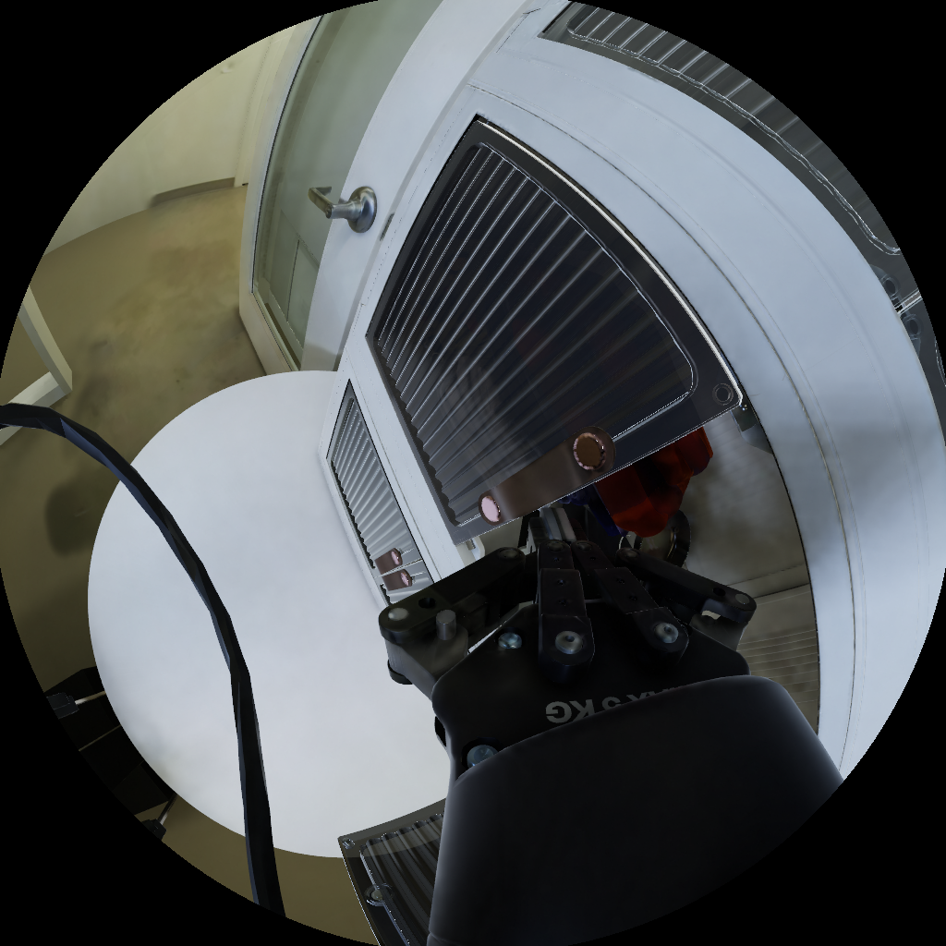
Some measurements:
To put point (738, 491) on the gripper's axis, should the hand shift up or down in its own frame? down
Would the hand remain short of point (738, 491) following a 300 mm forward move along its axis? Nope.
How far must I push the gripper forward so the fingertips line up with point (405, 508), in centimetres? 10.9
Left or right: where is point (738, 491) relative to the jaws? right
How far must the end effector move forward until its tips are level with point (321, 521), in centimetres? 28.0
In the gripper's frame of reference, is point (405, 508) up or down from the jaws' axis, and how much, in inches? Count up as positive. -1.5
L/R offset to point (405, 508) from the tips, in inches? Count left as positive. 4.0
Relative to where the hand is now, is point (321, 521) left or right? left
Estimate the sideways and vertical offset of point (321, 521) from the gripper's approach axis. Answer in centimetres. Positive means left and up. [28.9, -13.9]
